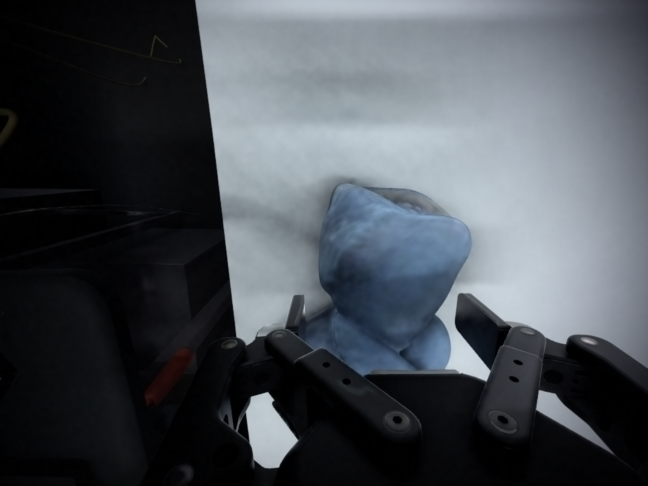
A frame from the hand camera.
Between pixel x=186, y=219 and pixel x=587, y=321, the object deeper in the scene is pixel x=186, y=219.
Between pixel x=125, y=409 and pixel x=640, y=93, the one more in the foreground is pixel x=640, y=93.
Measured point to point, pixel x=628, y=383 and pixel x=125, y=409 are 28 cm apart.
